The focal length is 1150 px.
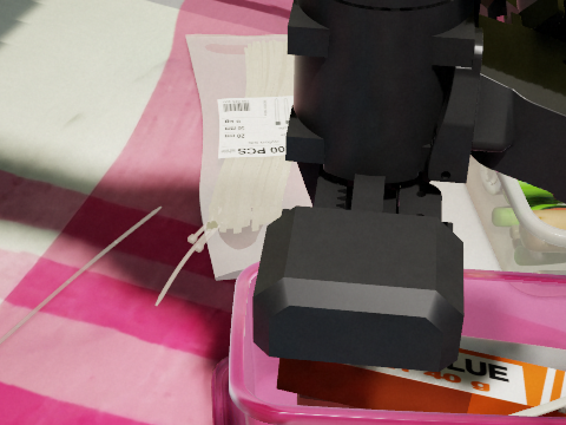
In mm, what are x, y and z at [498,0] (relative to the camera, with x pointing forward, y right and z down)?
(723, 135, -133)

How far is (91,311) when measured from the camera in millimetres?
611

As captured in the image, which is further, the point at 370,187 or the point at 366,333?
the point at 370,187

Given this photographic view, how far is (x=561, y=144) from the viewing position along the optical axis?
368 millimetres

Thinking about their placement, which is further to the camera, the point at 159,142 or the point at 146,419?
the point at 159,142

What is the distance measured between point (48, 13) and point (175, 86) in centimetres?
13.0

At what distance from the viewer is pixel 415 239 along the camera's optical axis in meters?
0.345

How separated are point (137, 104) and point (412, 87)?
0.429 m

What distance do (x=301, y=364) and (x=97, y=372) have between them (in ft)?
0.367

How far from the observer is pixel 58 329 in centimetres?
59.9

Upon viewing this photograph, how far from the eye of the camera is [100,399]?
56.4 cm

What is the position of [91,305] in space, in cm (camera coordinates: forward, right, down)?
(61.5, -10.2, 4.9)

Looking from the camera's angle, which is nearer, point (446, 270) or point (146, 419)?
point (446, 270)

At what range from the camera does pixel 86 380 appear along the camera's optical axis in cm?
57.3

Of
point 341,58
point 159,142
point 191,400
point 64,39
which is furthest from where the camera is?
point 64,39

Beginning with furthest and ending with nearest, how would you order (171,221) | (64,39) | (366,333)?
1. (64,39)
2. (171,221)
3. (366,333)

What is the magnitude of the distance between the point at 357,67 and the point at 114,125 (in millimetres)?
410

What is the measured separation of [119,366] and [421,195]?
250 millimetres

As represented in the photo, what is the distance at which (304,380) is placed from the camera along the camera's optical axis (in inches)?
21.15

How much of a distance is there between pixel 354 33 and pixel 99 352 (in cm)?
29.5

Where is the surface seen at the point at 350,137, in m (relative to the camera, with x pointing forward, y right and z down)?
(0.371, 0.022, -0.024)

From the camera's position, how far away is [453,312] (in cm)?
33.1

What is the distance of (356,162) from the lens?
376 mm
